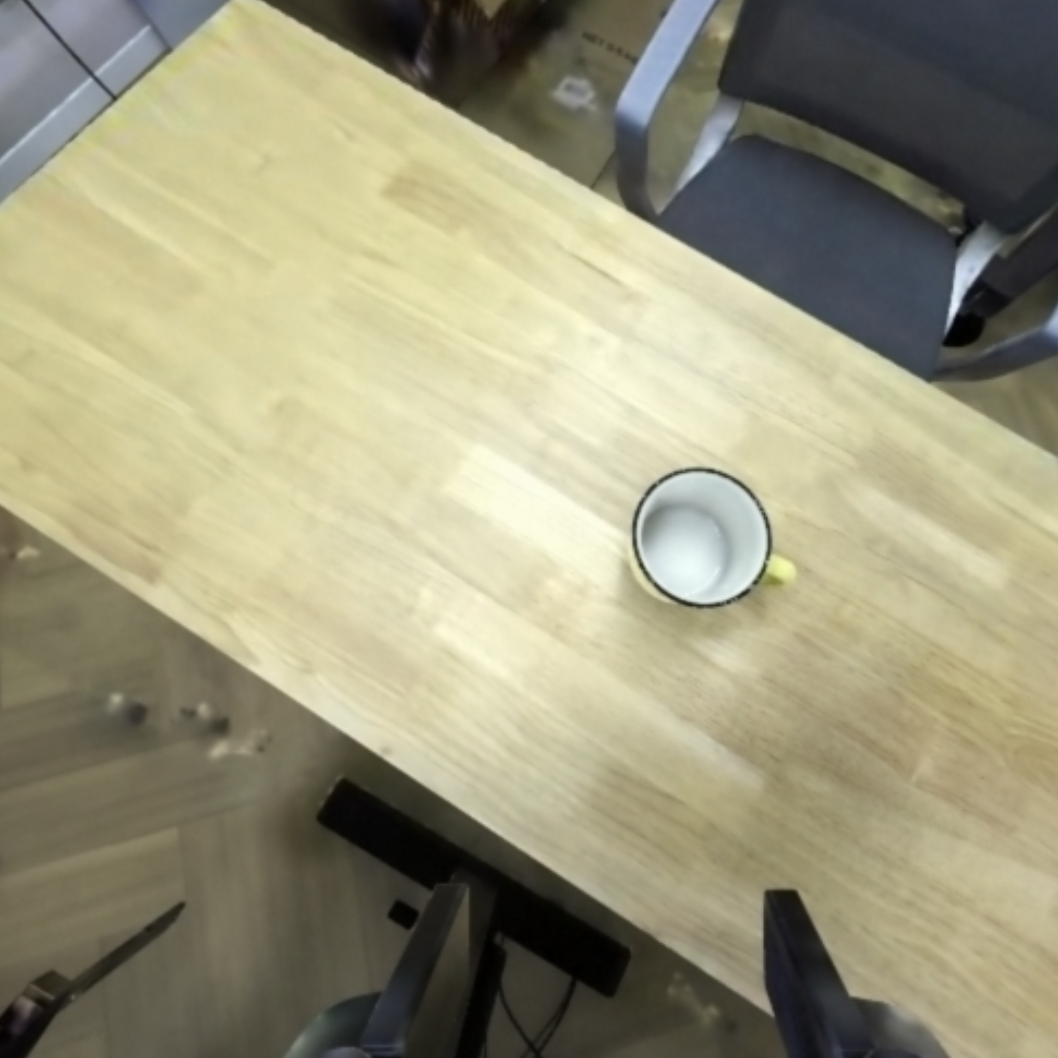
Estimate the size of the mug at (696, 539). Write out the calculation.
Real span ≈ 10.4 cm
Endpoints: (629, 560), (767, 517)
Apparent span = √((767 − 629)² + (560 − 517)²) = 145 px
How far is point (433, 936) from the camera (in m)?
0.10
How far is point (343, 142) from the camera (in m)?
0.52
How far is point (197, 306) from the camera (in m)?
0.47
